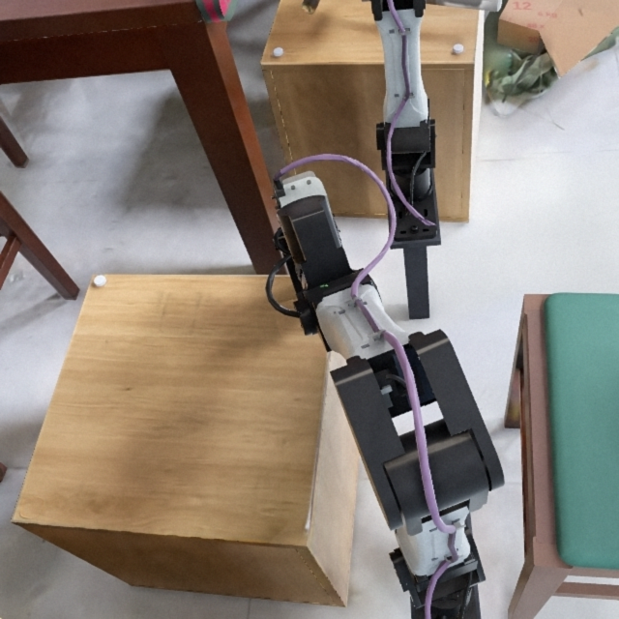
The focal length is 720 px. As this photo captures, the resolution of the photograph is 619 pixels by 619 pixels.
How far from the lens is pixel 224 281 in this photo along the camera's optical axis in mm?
1065

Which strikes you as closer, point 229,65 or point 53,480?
point 53,480

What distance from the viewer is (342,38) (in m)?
1.311

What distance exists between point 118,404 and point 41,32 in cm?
53.3

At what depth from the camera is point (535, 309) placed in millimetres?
971

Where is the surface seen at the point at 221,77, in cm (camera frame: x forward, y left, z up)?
(108.4, 13.2, 35.0)

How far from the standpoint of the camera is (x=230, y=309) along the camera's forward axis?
3.403ft

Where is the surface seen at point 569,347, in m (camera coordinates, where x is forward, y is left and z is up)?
(0.914, -0.331, -0.049)

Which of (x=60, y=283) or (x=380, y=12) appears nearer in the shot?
(x=380, y=12)

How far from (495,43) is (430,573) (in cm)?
149.0

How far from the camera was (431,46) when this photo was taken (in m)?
1.259

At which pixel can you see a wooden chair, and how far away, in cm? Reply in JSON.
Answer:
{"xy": [50, 267], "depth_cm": 154.5}

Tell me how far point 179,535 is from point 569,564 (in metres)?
0.453

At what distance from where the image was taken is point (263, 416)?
3.087 feet

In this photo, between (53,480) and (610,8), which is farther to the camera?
(610,8)

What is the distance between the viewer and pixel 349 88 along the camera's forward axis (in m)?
1.325

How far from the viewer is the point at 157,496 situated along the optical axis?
0.904 metres

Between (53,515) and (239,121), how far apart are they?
26.02 inches
